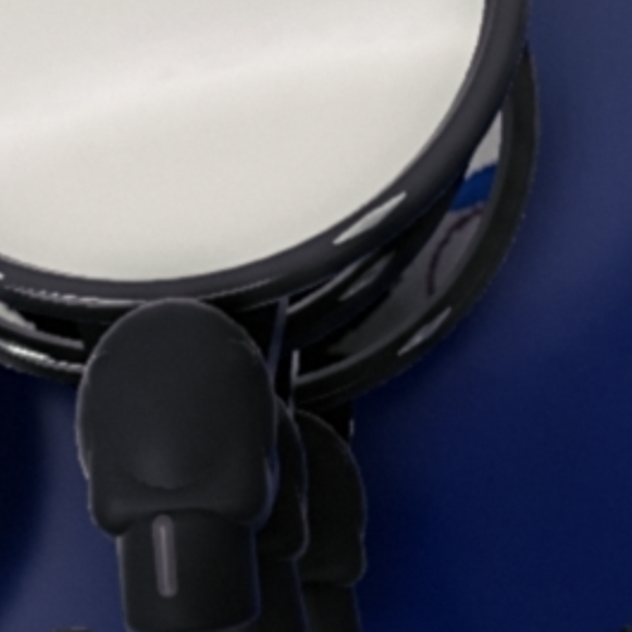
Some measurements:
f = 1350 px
**Question:** The surface at [242, 237] from the surface at [77, 265], distance? Tell me briefly.
**Answer:** Somewhere around 17 mm.

**Question:** Where along the depth axis is the surface at [127, 120], counting from the camera? Tell me briefly.
**Answer:** Looks like 139 mm.

**Question:** Depth estimate for the surface at [242, 237], please. Answer in a sentence.
**Answer:** The surface at [242, 237] sits about 135 mm away.

